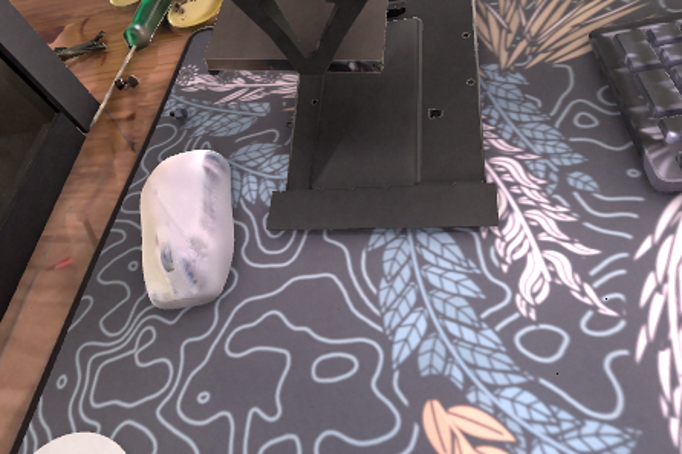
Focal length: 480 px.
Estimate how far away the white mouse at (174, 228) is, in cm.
30.1
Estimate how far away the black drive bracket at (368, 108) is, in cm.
33.4
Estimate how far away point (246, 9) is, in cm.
21.4
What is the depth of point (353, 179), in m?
0.308
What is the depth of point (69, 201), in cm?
39.5
